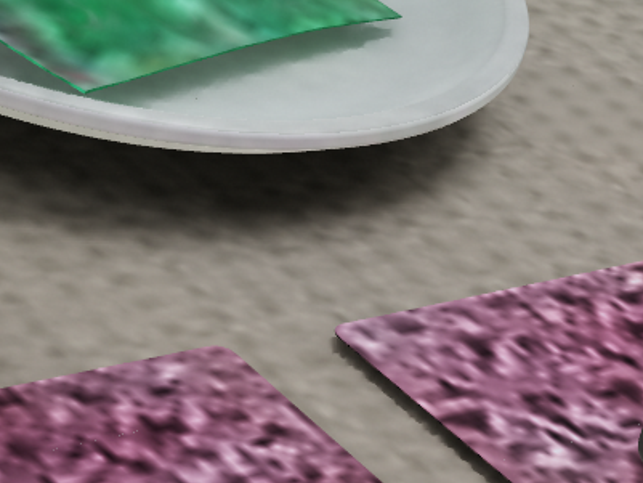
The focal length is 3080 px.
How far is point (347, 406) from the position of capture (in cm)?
50.6

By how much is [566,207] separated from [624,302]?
3.8 centimetres

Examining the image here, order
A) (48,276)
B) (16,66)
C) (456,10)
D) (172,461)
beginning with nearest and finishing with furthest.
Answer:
(172,461) → (48,276) → (16,66) → (456,10)

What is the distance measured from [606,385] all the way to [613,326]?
0.072 ft

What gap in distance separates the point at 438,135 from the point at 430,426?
0.360ft

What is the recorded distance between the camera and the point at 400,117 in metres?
0.557

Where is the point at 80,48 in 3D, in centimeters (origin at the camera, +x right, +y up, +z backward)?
(-4.4, 3.5, -56.3)

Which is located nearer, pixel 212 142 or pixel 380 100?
pixel 212 142

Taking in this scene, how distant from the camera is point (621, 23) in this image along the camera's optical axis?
679 millimetres

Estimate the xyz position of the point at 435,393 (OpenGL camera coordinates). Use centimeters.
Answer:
(1.9, -2.5, -51.2)

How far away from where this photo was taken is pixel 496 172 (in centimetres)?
59.7

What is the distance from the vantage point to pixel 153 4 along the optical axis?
58.2cm

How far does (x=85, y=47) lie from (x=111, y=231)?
4.5 centimetres

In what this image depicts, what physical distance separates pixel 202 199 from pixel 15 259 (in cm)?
4.9

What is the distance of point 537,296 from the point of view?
55.2 cm

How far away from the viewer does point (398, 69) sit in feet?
1.974

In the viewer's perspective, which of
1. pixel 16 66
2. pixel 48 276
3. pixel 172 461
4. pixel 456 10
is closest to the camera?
pixel 172 461

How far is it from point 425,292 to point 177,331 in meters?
0.055

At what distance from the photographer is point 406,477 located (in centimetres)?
49.2

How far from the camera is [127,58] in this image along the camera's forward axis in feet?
1.854

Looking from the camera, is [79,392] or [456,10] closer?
[79,392]

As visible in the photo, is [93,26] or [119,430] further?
[93,26]

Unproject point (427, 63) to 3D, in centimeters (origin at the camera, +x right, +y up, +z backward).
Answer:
(2.1, 3.5, -60.3)
